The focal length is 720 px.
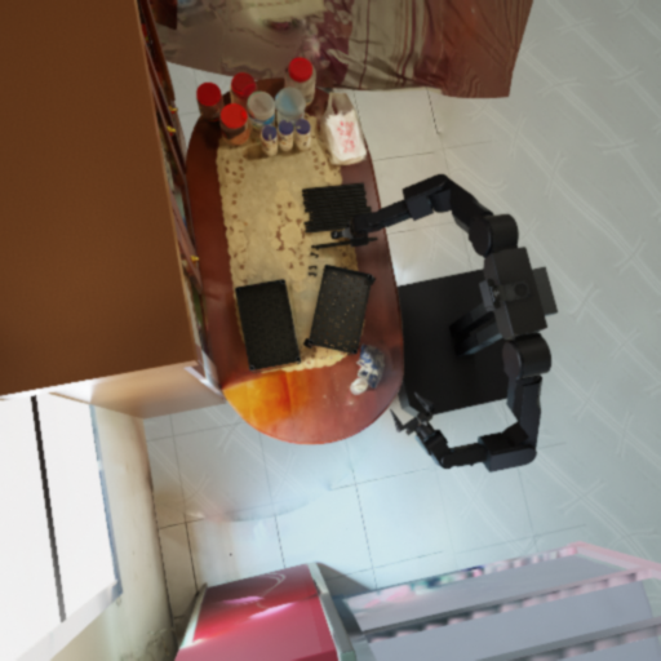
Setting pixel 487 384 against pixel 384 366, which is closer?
pixel 384 366

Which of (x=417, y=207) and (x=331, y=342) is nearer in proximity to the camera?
(x=417, y=207)

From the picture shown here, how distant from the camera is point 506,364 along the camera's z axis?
2.24 meters

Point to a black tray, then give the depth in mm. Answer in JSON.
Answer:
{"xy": [276, 283], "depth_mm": 2703}

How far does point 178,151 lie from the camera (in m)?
2.73

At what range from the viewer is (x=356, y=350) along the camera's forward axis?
269.6 cm

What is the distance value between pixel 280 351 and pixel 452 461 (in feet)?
2.52

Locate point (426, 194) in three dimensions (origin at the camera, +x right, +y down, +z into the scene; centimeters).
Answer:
(33.6, -47.6, 251.4)

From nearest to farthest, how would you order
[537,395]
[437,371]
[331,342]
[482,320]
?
[537,395] < [331,342] < [482,320] < [437,371]

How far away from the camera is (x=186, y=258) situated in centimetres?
224.8

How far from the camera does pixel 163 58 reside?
106.11 inches

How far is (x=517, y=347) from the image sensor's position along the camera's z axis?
216.1 cm

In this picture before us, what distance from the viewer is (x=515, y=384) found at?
7.254 feet

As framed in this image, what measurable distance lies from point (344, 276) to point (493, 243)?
2.367 feet

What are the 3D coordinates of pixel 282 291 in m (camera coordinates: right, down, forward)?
(-0.182, -0.148, 2.701)

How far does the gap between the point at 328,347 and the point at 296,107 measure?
91.9 cm

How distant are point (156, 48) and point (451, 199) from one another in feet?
3.96

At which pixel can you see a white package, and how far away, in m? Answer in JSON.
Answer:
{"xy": [346, 140], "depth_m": 2.841}

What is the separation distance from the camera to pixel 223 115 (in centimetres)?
271.3
